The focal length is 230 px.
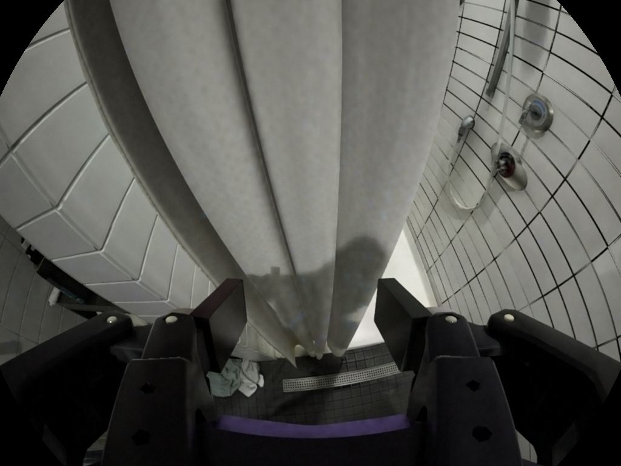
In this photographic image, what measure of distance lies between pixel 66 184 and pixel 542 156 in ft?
3.251

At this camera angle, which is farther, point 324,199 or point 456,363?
point 324,199

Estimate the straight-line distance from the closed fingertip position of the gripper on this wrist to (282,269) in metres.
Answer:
0.139

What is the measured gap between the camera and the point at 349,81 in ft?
0.341

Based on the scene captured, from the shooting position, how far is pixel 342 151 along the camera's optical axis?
14.6cm

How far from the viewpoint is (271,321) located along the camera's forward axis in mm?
566

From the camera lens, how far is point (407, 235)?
1.537 meters

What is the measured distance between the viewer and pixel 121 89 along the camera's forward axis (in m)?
0.091

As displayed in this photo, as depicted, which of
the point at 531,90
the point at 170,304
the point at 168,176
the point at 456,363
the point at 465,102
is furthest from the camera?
the point at 465,102

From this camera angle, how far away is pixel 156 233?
29.9 cm

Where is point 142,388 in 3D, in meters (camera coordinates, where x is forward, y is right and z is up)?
(0.022, -0.024, -0.023)

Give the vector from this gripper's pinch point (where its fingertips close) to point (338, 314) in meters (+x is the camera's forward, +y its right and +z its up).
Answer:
(0.341, 0.056, -0.134)

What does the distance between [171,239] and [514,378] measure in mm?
424

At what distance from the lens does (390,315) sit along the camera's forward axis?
7.7 cm

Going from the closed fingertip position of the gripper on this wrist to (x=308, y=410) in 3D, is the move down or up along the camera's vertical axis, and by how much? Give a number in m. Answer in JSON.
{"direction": "down", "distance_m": 0.903}

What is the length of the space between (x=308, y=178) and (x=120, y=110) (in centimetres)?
12.8

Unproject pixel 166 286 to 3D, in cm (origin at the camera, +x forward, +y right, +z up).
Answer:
(30.8, -22.3, -8.2)

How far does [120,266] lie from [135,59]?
0.244 meters

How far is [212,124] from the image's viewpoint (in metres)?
0.092

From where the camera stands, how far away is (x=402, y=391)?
1.000m

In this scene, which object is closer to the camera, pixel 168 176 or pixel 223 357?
pixel 223 357

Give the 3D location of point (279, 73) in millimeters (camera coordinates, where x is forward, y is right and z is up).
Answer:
(78, -12, 64)

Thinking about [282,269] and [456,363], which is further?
[282,269]

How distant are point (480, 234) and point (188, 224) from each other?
1.020 metres

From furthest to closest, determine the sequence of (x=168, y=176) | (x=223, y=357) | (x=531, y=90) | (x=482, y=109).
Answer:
1. (x=482, y=109)
2. (x=531, y=90)
3. (x=168, y=176)
4. (x=223, y=357)

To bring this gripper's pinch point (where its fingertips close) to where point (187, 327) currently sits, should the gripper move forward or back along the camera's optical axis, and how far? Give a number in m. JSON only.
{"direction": "back", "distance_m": 0.054}

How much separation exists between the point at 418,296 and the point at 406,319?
4.775ft
